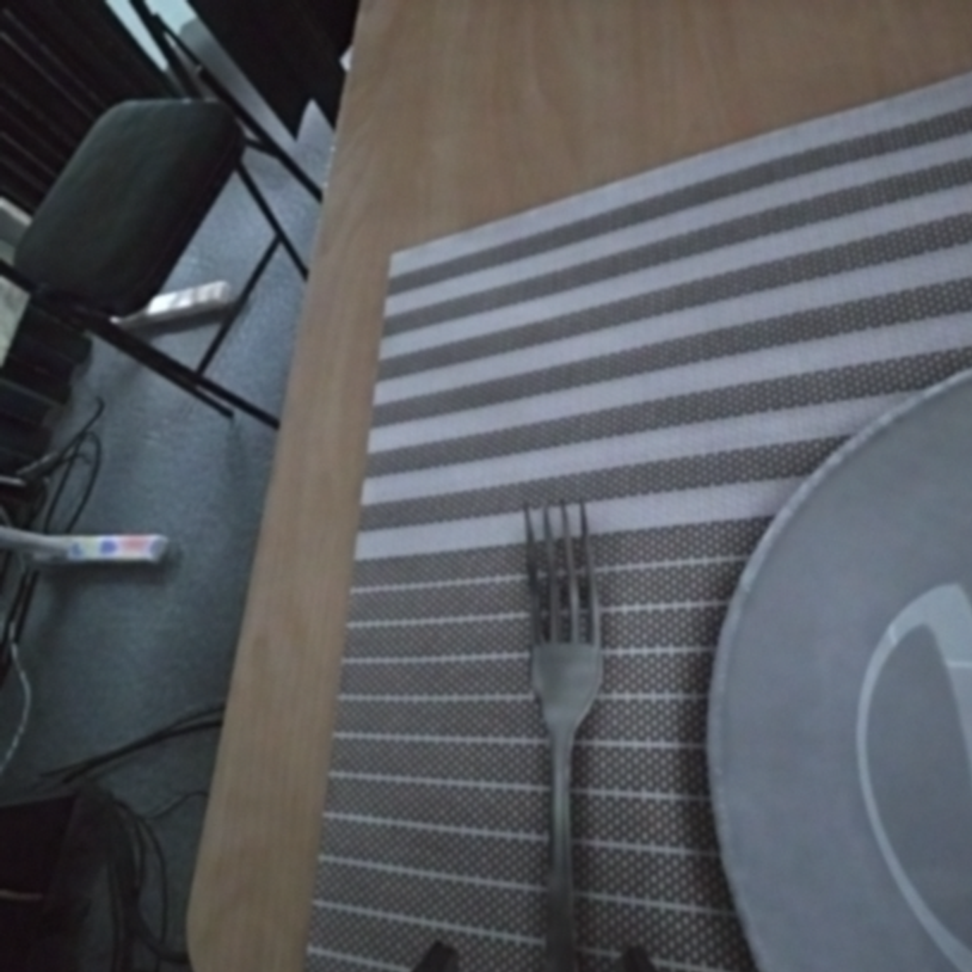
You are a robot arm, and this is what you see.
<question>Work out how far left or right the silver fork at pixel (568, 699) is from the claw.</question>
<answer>From here, 9 millimetres right.</answer>
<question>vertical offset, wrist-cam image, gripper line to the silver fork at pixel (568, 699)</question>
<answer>Offset is 24 millimetres up.</answer>
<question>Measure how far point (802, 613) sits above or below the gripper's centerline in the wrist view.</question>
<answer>Approximately 56 millimetres up.</answer>
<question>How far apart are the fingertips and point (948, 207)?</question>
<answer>approx 231 millimetres</answer>
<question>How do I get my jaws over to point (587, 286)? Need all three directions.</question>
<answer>18 millimetres right, 147 millimetres up and 137 millimetres forward.</answer>
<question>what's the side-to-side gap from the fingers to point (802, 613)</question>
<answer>It's 67 millimetres right.</answer>
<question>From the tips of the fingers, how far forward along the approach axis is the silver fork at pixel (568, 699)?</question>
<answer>48 millimetres in the pointing direction.</answer>
